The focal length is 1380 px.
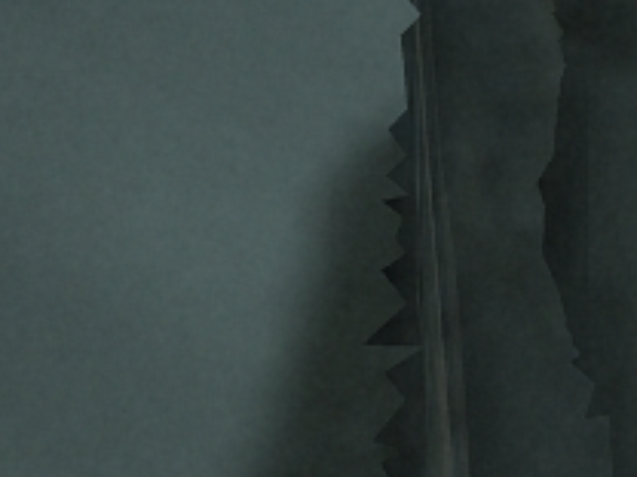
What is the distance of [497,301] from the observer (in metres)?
0.100

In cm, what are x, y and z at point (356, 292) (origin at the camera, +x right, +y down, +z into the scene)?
(0.2, 0.3, 7.3)

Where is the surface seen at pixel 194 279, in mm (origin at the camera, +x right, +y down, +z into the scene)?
(-6, 2, 74)

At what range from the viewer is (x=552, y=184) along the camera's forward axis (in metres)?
0.135

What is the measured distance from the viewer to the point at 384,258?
7.3cm

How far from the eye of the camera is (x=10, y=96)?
0.079m

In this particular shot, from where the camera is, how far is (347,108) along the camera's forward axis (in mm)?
77

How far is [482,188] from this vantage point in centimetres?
10.1

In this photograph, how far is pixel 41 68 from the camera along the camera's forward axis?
7.9 cm

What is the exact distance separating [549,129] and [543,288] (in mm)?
13

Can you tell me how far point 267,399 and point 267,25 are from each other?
22mm

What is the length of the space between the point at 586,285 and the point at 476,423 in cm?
4.4

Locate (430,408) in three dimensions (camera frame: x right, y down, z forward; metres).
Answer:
(0.006, 0.010, 0.079)

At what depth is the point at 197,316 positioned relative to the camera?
73 mm

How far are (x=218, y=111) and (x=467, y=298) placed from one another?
1.11 inches

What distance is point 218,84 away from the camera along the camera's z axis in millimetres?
78
